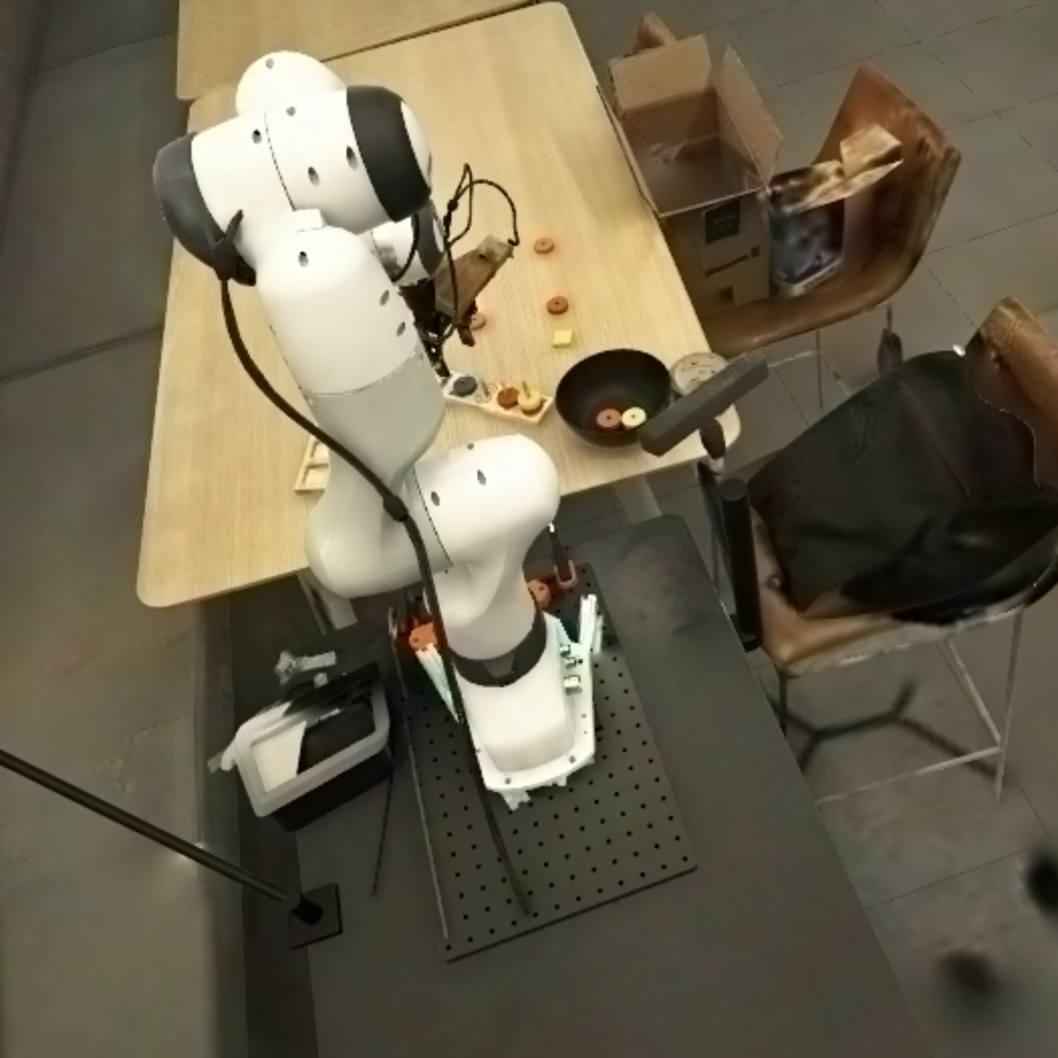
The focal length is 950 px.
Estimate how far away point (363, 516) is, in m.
0.86
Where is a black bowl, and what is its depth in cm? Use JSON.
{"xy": [593, 385], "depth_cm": 145.1}
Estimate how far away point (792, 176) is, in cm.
171.5
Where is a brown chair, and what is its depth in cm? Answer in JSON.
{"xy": [790, 321], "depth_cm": 186.7}
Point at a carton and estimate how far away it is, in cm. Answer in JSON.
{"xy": [712, 256], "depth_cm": 182.0}
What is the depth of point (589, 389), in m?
1.45
